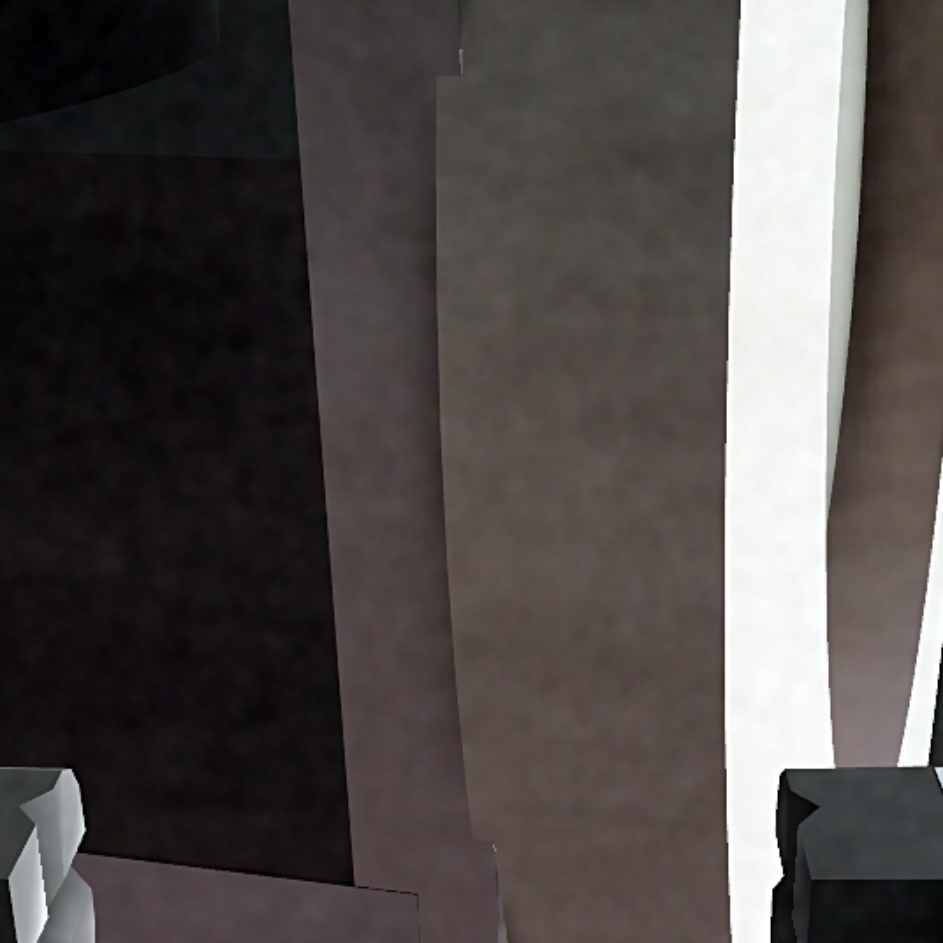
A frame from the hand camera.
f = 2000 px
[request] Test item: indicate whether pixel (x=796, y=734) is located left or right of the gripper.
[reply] right
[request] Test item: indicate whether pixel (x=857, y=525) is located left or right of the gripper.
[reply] right
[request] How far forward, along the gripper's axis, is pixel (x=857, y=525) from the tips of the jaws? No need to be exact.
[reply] approx. 0.33 meters
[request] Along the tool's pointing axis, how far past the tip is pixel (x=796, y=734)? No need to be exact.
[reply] approx. 0.11 meters
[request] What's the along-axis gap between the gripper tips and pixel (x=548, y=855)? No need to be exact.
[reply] approx. 0.07 meters
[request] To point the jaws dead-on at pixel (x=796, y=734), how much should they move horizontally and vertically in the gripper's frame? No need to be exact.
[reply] right: 0.04 meters, down: 0.05 meters
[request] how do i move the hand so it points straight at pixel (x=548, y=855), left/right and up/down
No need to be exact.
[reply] right: 0.01 meters, down: 0.04 meters
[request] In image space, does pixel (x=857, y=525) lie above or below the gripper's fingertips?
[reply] above
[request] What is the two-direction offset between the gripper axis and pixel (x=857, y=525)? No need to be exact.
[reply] right: 0.08 meters, down: 0.10 meters
